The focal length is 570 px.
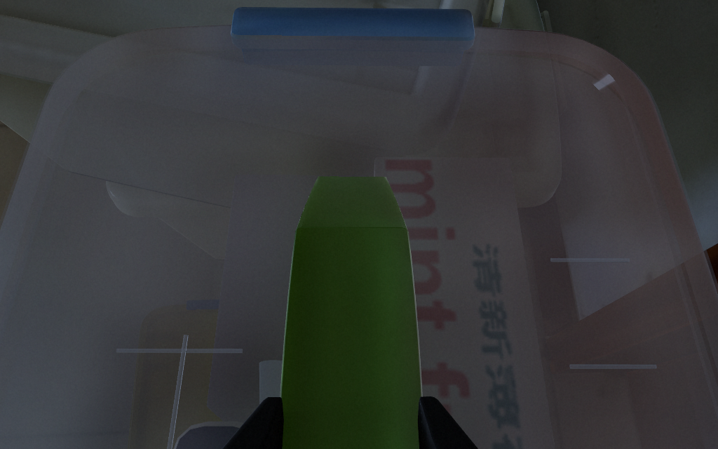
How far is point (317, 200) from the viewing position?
14.1 centimetres

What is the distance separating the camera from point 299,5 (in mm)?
431

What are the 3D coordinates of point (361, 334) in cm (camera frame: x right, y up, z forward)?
(0.1, -2.3, 11.6)

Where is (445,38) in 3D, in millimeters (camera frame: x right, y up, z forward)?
(29, 63, 193)

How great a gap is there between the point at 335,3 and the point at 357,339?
37.1 cm

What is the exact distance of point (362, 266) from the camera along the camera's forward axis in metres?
0.123

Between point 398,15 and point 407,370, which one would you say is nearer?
point 407,370

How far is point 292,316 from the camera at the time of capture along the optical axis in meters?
0.118

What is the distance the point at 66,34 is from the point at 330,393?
389 millimetres

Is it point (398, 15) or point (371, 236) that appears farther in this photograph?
point (398, 15)

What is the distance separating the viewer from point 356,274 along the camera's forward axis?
12.2cm

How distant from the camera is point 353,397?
0.110 m

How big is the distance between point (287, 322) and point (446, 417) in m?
0.039

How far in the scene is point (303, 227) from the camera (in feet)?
0.419

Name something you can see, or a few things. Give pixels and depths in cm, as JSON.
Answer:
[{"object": "small clear box", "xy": [346, 28], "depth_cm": 19.3}]

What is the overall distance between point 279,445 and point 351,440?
14mm

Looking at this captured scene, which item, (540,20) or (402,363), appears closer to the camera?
(402,363)

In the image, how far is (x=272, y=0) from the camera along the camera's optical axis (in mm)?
433
